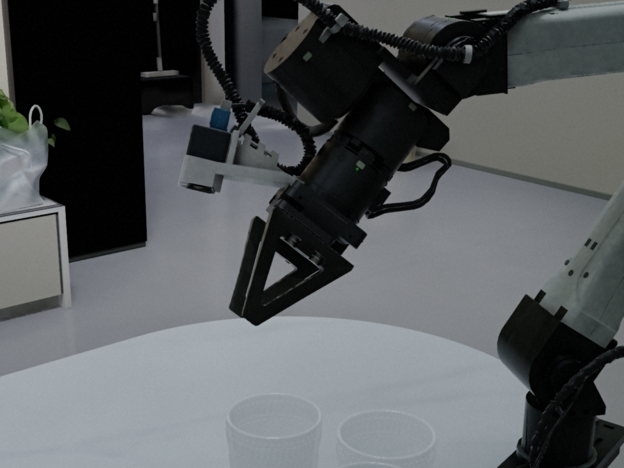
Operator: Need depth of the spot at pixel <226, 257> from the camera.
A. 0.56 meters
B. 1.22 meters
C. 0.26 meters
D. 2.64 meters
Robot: D
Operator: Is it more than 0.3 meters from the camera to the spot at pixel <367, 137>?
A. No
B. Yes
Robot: B
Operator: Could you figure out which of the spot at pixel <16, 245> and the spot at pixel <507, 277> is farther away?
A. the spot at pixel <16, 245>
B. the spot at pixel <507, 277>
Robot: B
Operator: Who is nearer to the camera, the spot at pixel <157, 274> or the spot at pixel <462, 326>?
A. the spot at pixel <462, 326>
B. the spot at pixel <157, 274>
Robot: A
